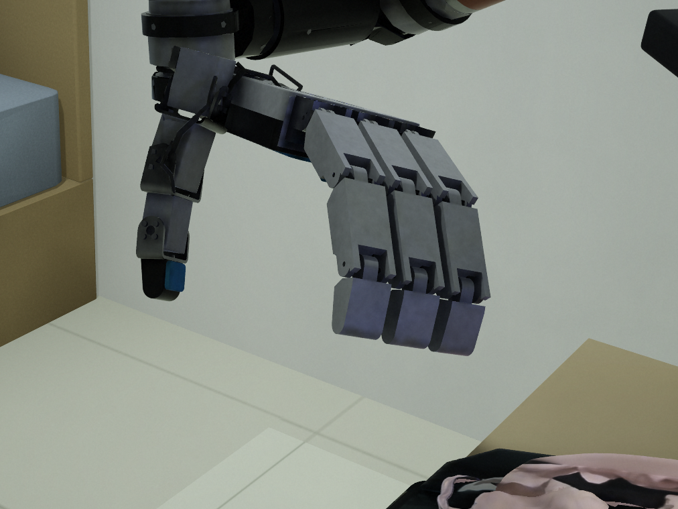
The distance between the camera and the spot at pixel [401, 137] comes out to 76.3 cm.
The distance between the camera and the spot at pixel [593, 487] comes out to 83.6 cm.
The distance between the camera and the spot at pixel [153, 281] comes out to 79.1 cm.
